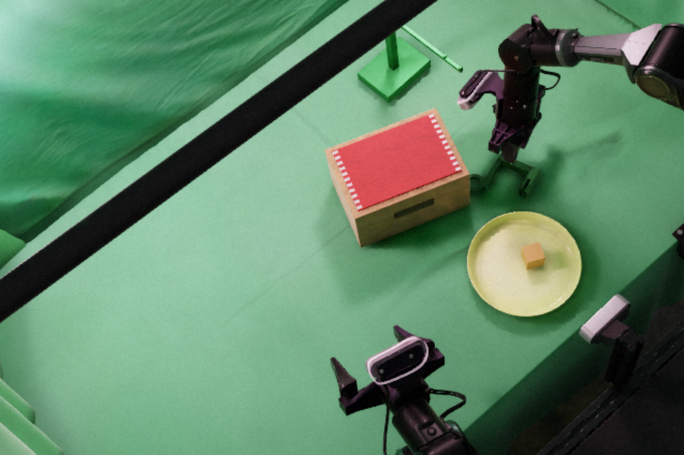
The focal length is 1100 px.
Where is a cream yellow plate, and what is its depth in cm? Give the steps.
Position in the image: (519, 229)
Opposite edges: (485, 224), (563, 303)
Size in pixels = sqrt((563 - 485)^2 + (303 - 224)^2) = 111 px
Real size ≈ 18.1 cm
Depth = focal length * real size / size in pixels = 1100 * 18.1 / 111 = 179.4 cm
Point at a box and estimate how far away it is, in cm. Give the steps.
Position in the image: (377, 216)
Opposite edges: (340, 199), (458, 153)
Size in pixels = sqrt((458 - 340)^2 + (199 - 153)^2) = 127 px
Real size ≈ 20.6 cm
Depth = focal length * real size / size in pixels = 1100 * 20.6 / 127 = 178.4 cm
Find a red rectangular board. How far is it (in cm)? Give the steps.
Position in the image: (418, 162)
Opposite edges: (344, 181), (447, 141)
Size in pixels = sqrt((447 - 344)^2 + (181 - 141)^2) = 110 px
Real size ≈ 18.0 cm
Depth = focal length * real size / size in pixels = 1100 * 18.0 / 110 = 180.0 cm
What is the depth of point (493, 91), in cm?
177.5
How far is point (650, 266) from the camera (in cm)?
179.4
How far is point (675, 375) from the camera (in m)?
1.762
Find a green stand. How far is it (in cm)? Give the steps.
Position in the image: (388, 84)
Opposite edges: (374, 92), (413, 46)
Size in pixels = sqrt((413 - 374)^2 + (92 - 46)^2) = 60 px
Real size ≈ 11.5 cm
Depth = focal length * real size / size in pixels = 1100 * 11.5 / 60 = 210.8 cm
